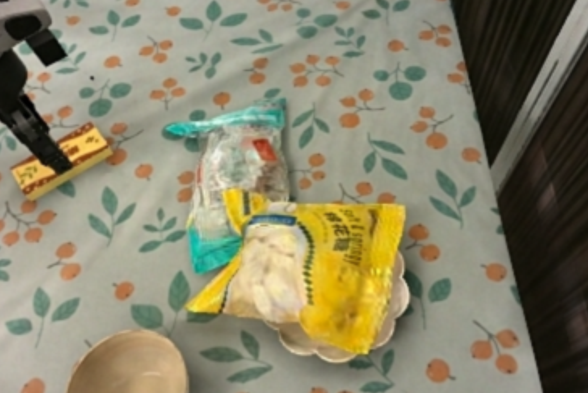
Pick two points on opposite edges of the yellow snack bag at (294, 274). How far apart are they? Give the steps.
Physical size ≈ 14.5 cm
Edges: (282, 323), (313, 203)
Size in the image = √((313 − 282)² + (323 − 203)²) = 124 px
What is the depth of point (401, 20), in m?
0.77
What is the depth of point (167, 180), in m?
0.64
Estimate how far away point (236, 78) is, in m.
0.72
